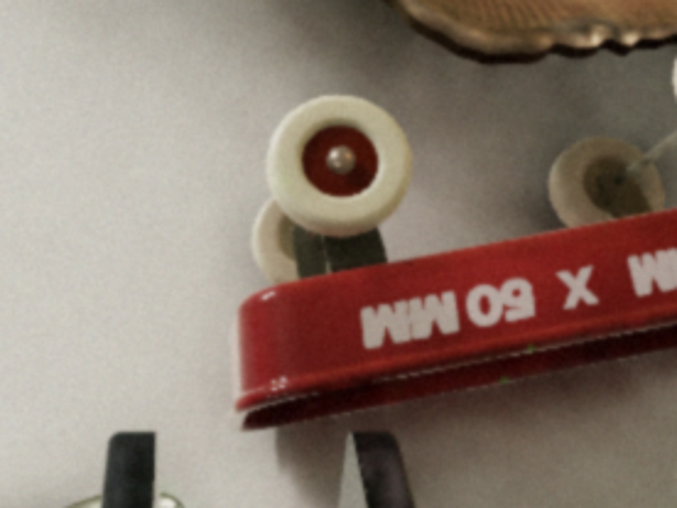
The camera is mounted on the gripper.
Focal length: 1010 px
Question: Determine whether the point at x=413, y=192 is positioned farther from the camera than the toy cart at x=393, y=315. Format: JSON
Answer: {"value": true}

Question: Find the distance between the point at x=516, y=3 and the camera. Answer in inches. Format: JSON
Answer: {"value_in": 6.7}

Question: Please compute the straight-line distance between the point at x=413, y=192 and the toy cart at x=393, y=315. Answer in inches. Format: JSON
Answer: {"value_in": 2.7}

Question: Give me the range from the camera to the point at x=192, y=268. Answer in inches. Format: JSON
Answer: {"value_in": 7.8}

